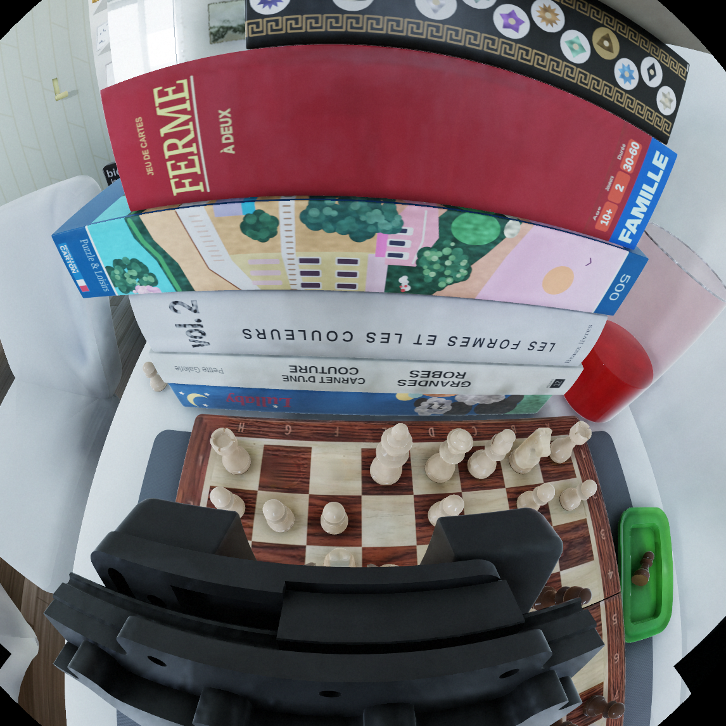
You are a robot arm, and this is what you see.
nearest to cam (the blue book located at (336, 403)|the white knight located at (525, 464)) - the white knight
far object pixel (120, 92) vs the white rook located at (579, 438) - the white rook located at (579, 438)
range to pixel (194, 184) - 4 in
